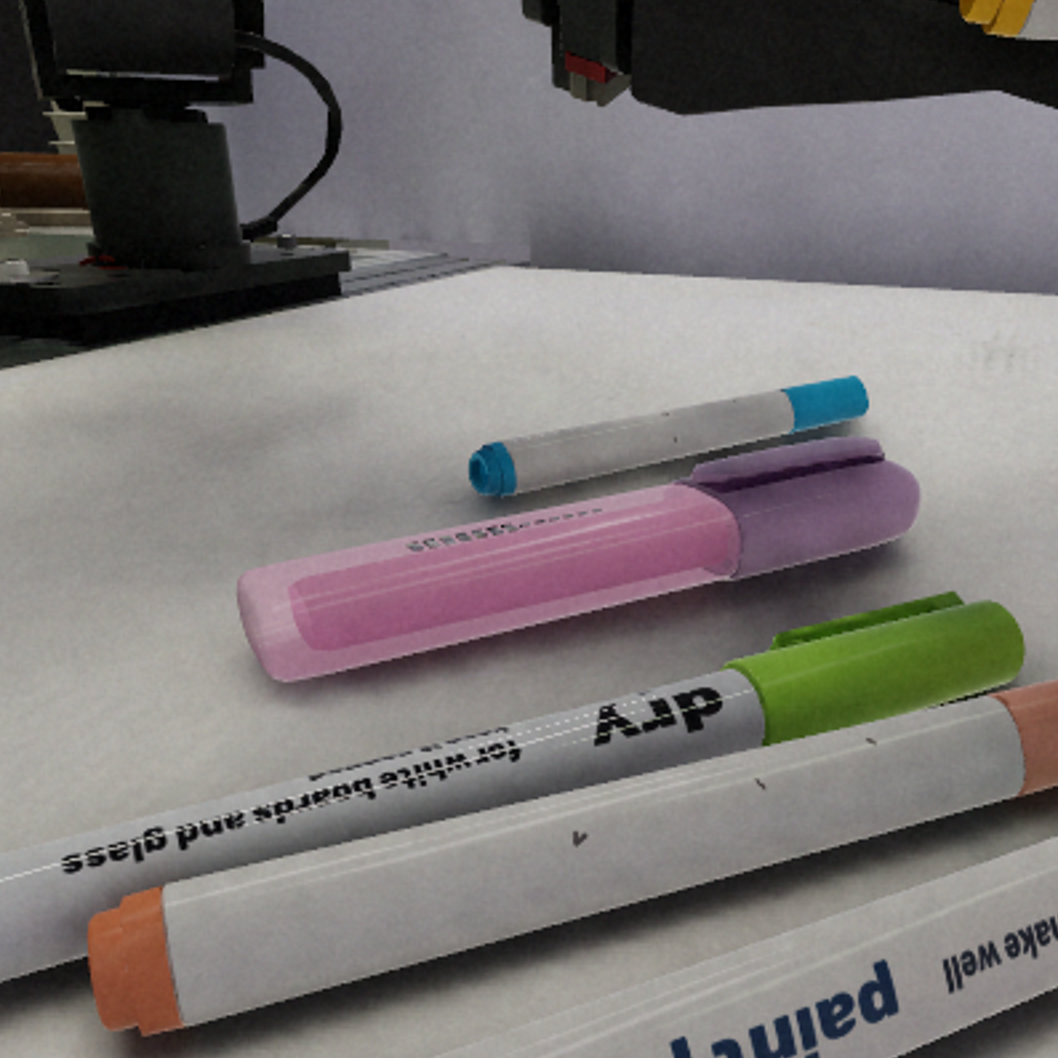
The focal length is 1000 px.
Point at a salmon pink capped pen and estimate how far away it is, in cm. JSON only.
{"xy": [976, 742], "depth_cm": 11.0}
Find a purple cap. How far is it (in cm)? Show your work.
Pixel: (843, 483)
Edges: (785, 445), (812, 560)
Size in the image = sqrt((812 - 785)^2 + (560 - 445)^2) = 118 px
True size ≈ 2.2 cm
Depth = focal length * true size / size in the image = 1000 * 2.2 / 118 = 18.6 cm
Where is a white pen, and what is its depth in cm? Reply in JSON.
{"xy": [536, 459], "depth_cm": 21.9}
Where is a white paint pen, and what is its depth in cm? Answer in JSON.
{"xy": [651, 1048], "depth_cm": 7.1}
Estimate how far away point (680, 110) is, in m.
0.145
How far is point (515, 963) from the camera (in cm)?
9.4
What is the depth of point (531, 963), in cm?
9.4
